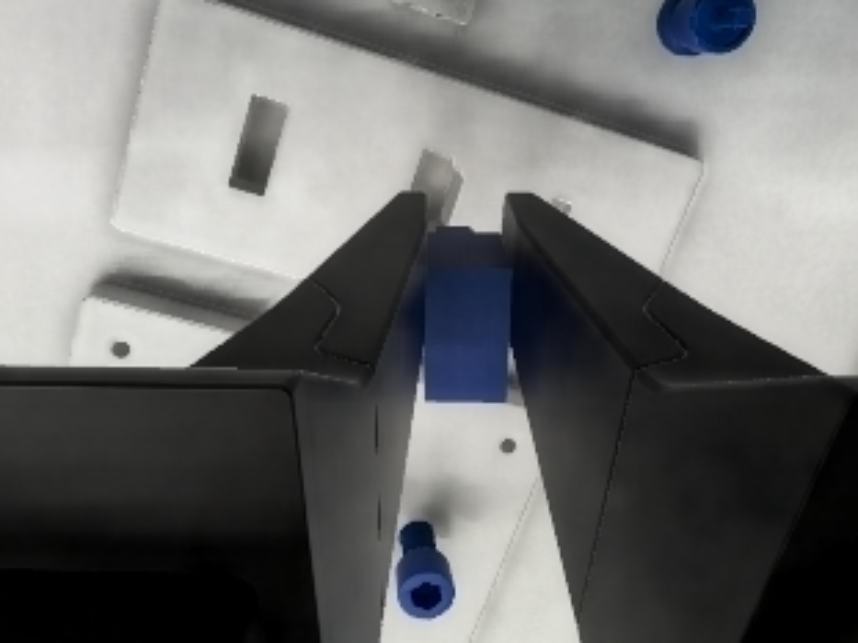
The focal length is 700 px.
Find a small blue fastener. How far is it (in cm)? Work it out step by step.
Location: (412, 575)
Endpoints: (424, 521), (424, 618)
Apparent size = 618 - 521 = 97 px
Actual size ~ 2.1 cm
Depth = focal length * actual size / apparent size = 700 * 2.1 / 97 = 15.2 cm
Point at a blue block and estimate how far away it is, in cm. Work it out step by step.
Location: (473, 368)
Endpoints: (464, 402), (470, 226)
Apparent size = sqrt((470 - 464)**2 + (402 - 226)**2) = 176 px
Actual size ~ 2.7 cm
Depth = focal length * actual size / apparent size = 700 * 2.7 / 176 = 10.7 cm
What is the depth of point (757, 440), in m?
0.041
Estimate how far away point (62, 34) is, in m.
0.141
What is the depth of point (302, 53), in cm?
13.8
